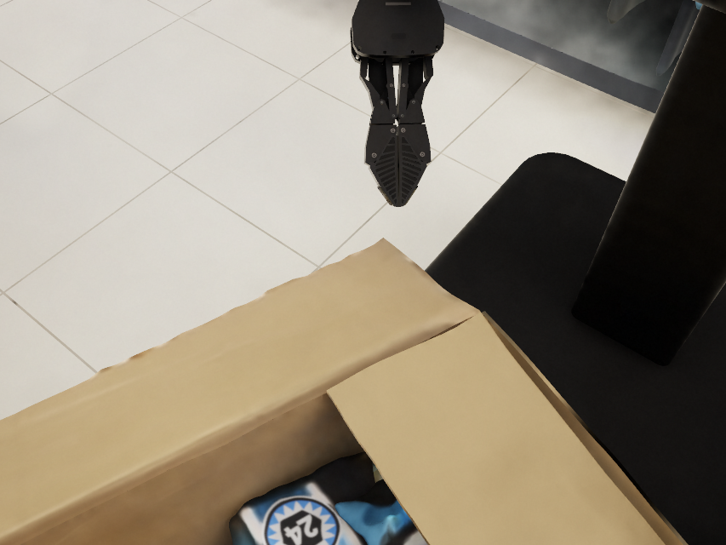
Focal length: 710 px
From the lens, pixel (596, 301) is about thirty-eight inches away.
From the lens, pixel (422, 473) is about twenty inches away.
From the lens, pixel (582, 542) is about nineteen inches away.
From the lens, pixel (654, 292) is about thirty-five inches away.
From the lens, pixel (293, 291) is about twenty-seven inches away.
From the lens, pixel (414, 499) is about twenty inches away.
Going straight from pixel (414, 499) to pixel (654, 292) covers twenty-one inches.
Pixel (185, 363) has a depth from the camera of twenty-five inches.
